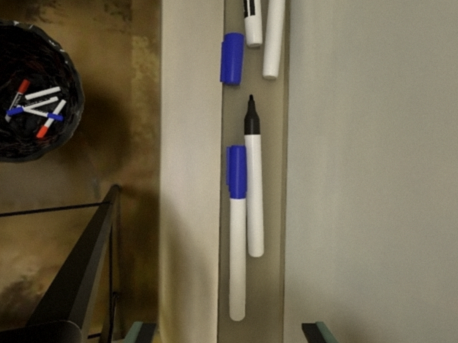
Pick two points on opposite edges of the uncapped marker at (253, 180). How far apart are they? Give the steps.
Real size: about 12.7 cm
Opposite edges: (251, 94), (256, 256)
Apparent size = sqrt((256 - 251)^2 + (256 - 94)^2) = 162 px
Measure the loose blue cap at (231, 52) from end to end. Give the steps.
Real size: about 3.8 cm
Opposite edges: (230, 85), (233, 32)
Apparent size = sqrt((233 - 230)^2 + (85 - 32)^2) = 53 px
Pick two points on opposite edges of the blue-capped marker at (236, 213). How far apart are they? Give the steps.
Real size: about 13.6 cm
Opposite edges: (236, 145), (236, 320)
Apparent size = 320 - 145 = 175 px
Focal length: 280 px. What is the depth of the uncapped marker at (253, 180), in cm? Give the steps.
Distance from the camera = focal length * real size / apparent size = 280 * 12.7 / 162 = 22.0 cm
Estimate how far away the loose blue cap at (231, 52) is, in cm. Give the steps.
Distance from the camera = focal length * real size / apparent size = 280 * 3.8 / 53 = 20.1 cm
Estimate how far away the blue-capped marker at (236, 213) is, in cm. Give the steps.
Distance from the camera = focal length * real size / apparent size = 280 * 13.6 / 175 = 21.8 cm
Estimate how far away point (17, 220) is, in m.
0.870
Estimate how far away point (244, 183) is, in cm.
21.5
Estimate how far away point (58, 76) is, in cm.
80.1
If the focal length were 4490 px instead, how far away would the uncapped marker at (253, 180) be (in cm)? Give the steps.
Distance from the camera = focal length * real size / apparent size = 4490 * 12.7 / 162 = 352.0 cm
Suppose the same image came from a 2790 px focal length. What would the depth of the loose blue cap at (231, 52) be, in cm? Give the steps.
Distance from the camera = focal length * real size / apparent size = 2790 * 3.8 / 53 = 200.0 cm
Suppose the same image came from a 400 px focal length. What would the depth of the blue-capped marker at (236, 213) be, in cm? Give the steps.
Distance from the camera = focal length * real size / apparent size = 400 * 13.6 / 175 = 31.1 cm
